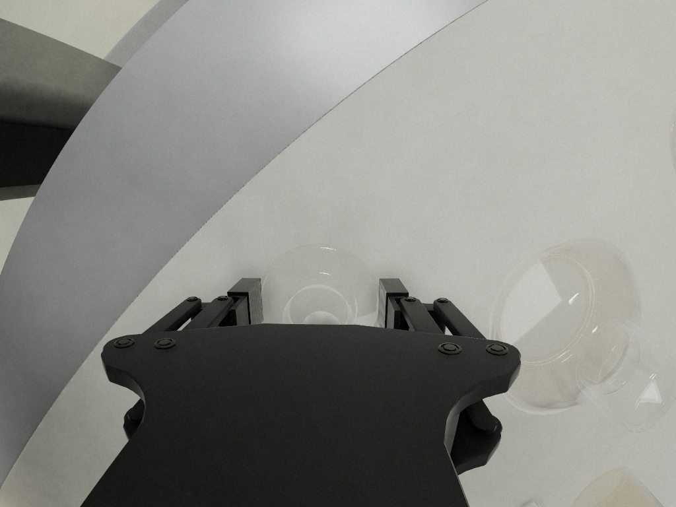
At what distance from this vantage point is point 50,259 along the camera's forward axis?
163 millimetres

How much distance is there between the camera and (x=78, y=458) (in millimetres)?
196

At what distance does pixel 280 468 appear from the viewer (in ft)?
0.11

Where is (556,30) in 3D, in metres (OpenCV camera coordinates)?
(0.114, -0.116, 0.123)

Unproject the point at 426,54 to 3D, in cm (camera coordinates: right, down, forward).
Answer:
(4.0, -9.0, 13.1)

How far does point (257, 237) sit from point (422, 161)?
0.08m

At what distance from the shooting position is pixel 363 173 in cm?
14.4

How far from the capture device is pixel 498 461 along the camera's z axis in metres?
0.17

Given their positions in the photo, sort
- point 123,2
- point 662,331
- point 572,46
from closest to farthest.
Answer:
1. point 572,46
2. point 662,331
3. point 123,2

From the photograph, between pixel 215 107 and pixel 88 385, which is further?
pixel 88 385

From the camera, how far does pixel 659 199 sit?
0.14 meters

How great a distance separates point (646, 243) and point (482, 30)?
15.5 cm

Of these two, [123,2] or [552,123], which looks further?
[123,2]

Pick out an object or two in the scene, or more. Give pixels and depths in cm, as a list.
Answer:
- clear glassware (618, 384): 7.7 cm

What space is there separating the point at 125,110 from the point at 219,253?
0.10 metres

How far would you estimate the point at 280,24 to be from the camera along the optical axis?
13.4 centimetres

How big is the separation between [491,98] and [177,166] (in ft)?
0.50

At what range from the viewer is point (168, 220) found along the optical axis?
0.508 feet
